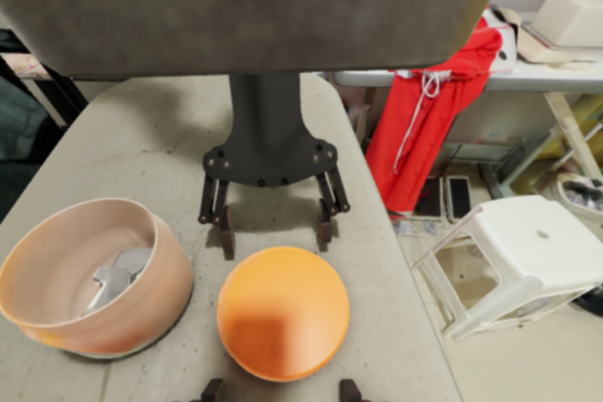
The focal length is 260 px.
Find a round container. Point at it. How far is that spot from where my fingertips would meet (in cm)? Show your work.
Where the fingertips would meet: at (281, 395), depth ~ 15.3 cm
Round container: at (52, 304), depth ~ 16.9 cm
Ahead = object depth - fingertip depth = 16.9 - 15.3 = 1.6 cm
Right of the fingertips ~ -14.9 cm
Down from the fingertips ~ -4.9 cm
Distance = sqrt(ahead**2 + right**2 + down**2) = sqrt(1.6**2 + (-14.9)**2 + (-4.9)**2) = 15.8 cm
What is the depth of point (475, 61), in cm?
66.5
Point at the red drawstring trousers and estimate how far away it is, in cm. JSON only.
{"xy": [403, 160], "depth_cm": 89.2}
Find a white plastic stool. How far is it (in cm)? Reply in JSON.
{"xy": [547, 261], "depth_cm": 69.4}
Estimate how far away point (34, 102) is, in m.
0.622
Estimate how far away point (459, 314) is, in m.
0.901
